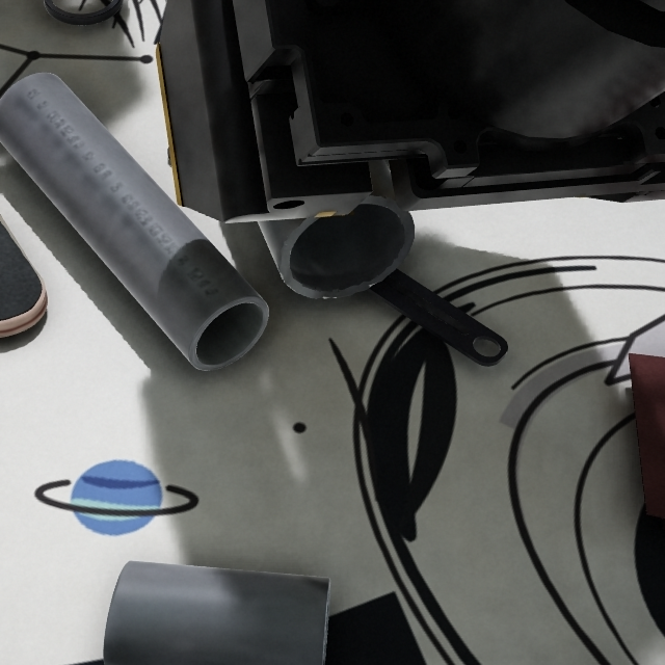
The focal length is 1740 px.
- Tell me which of the dark ring at [89, 21] and the grey pipe at [138, 237] sits nearer to the lens. Use a full sentence.
- Measured from the camera, the closer of the dark ring at [89, 21] and the grey pipe at [138, 237] is the grey pipe.
- Tell me which of the spot at [486, 548] and the spot at [293, 26] sits nearer to the lens. Use a full sentence.
- Measured from the camera, the closer of the spot at [486, 548] and the spot at [293, 26] is the spot at [293, 26].
- Tell me which of the spot at [416, 205] and the black strip at [436, 320] sits nearer to the lens. Use a full sentence.
- Measured from the camera, the closer of the spot at [416, 205] and the black strip at [436, 320] is the spot at [416, 205].
- Along the viewing direction, how far away is the spot at [327, 245]? Roughly is fine. Use a full sentence.
- Measured from the camera, the spot at [327, 245] is 42 centimeters away.
- Find the distance between the spot at [211, 520] and the camera. Roughly is fine. Use a full sentence.
- From the lens, the spot at [211, 520] is about 37 centimeters away.
- What distance separates the spot at [448, 570] from the camera? Roughly is fine. Use a full sentence.
- The spot at [448, 570] is at a depth of 37 centimeters.
- How far is the spot at [316, 382] from me, looking through this camera? Roughly is fine. Use a full sentence.
- The distance between the lens and the spot at [316, 382] is 40 centimeters.
